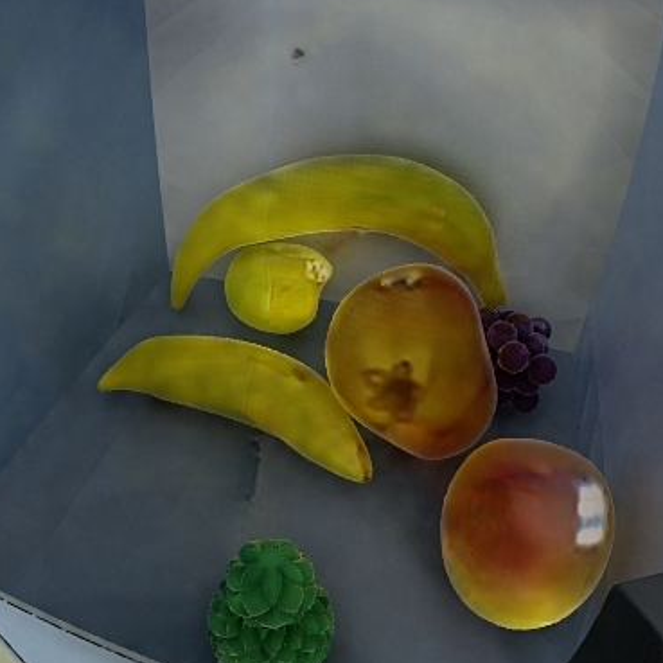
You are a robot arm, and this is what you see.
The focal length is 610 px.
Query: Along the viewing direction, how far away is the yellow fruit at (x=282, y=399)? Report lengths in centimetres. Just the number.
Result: 25.7
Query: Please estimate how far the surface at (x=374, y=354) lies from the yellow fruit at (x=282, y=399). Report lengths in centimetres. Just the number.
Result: 4.8
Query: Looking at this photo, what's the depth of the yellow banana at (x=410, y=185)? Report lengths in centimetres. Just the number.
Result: 28.0
